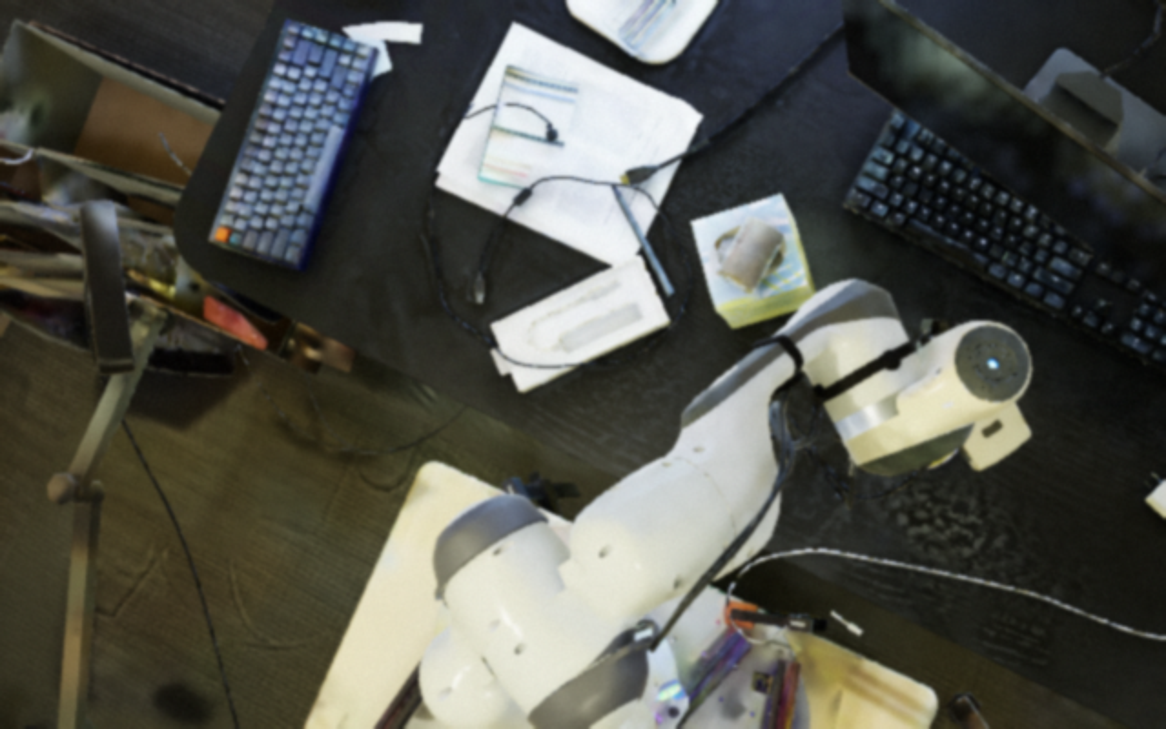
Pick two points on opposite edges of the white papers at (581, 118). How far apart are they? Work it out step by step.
Real size ~ 15.3 cm
Opposite edges: (555, 176), (606, 67)
Apparent size = sqrt((606 - 555)**2 + (176 - 67)**2) = 120 px
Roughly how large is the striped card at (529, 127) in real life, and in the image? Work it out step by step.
Real size ~ 14.6 cm
Opposite edges: (514, 187), (542, 76)
Apparent size = sqrt((542 - 514)**2 + (187 - 76)**2) = 114 px
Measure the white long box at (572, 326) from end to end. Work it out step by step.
Real size ~ 20.4 cm
Opposite edges: (506, 357), (655, 288)
Apparent size = sqrt((655 - 506)**2 + (357 - 288)**2) = 164 px
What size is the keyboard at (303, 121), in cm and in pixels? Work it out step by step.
Real size ~ 30.5 cm
Opposite edges: (256, 256), (334, 34)
Apparent size = sqrt((334 - 256)**2 + (256 - 34)**2) = 235 px
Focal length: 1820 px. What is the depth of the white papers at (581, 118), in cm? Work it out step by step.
Distance from the camera = focal length * real size / apparent size = 1820 * 15.3 / 120 = 232.1 cm
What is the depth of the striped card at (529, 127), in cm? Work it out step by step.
Distance from the camera = focal length * real size / apparent size = 1820 * 14.6 / 114 = 233.1 cm
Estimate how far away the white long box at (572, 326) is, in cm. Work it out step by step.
Distance from the camera = focal length * real size / apparent size = 1820 * 20.4 / 164 = 226.4 cm
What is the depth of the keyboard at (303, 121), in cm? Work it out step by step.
Distance from the camera = focal length * real size / apparent size = 1820 * 30.5 / 235 = 236.2 cm
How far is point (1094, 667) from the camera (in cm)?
207.9
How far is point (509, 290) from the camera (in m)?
2.30
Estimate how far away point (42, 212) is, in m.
2.98
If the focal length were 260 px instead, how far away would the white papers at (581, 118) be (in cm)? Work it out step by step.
Distance from the camera = focal length * real size / apparent size = 260 * 15.3 / 120 = 33.1 cm
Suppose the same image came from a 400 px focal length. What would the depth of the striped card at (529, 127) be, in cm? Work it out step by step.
Distance from the camera = focal length * real size / apparent size = 400 * 14.6 / 114 = 51.2 cm
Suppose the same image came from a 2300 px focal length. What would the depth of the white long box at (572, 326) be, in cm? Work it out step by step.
Distance from the camera = focal length * real size / apparent size = 2300 * 20.4 / 164 = 286.1 cm
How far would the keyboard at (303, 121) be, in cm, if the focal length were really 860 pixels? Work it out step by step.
Distance from the camera = focal length * real size / apparent size = 860 * 30.5 / 235 = 111.6 cm
